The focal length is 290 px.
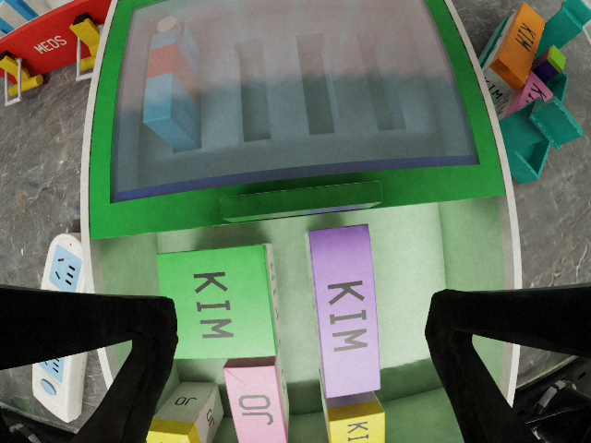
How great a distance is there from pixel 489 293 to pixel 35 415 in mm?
450

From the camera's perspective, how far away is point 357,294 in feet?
0.456

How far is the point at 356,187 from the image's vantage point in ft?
0.349

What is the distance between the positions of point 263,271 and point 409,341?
13.3 centimetres

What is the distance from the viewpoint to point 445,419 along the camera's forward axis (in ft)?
0.499

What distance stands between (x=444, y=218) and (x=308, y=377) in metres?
0.155

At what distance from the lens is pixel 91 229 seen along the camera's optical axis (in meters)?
0.124

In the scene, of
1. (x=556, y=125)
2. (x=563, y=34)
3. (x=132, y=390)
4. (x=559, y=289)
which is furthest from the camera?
(x=563, y=34)

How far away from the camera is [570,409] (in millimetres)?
138

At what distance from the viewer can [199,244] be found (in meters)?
0.205

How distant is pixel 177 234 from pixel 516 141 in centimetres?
27.3

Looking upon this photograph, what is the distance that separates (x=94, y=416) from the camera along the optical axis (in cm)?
4.4

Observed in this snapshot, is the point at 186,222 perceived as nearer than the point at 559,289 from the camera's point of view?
No

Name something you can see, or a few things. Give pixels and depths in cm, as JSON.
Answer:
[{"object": "purple box", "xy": [344, 314], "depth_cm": 13.8}, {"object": "small lime-green block", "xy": [553, 62], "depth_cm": 14.5}, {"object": "green box", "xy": [240, 323], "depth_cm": 14.4}, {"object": "orange box", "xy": [510, 77], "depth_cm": 17.0}]

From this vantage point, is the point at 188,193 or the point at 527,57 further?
the point at 527,57

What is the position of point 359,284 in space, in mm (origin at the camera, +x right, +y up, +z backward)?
(31, -31, -139)

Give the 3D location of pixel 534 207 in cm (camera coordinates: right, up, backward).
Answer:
(22.8, 1.4, -21.6)

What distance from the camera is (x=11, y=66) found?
17.8cm
